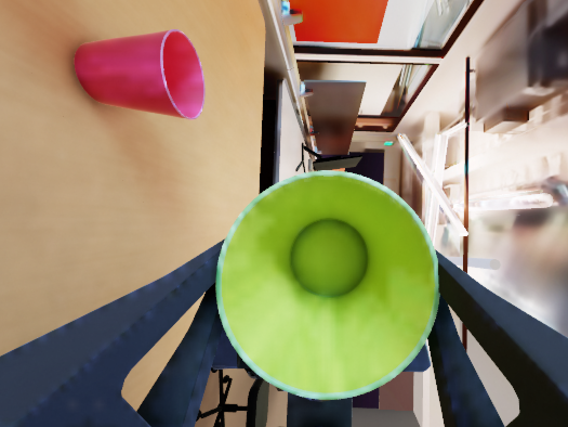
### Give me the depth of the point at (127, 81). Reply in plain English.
The point at (127, 81) lies at roughly 10.1 in from the camera.

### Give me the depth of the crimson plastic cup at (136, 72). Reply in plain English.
The crimson plastic cup at (136, 72) lies at roughly 9.8 in from the camera.

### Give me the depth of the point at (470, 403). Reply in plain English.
The point at (470, 403) lies at roughly 3.0 in from the camera.

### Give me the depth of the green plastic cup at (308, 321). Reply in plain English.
The green plastic cup at (308, 321) lies at roughly 5.4 in from the camera.

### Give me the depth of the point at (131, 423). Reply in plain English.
The point at (131, 423) lies at roughly 2.6 in from the camera.

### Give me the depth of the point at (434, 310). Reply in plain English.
The point at (434, 310) lies at roughly 3.3 in from the camera.

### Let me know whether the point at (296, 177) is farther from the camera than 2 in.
Yes

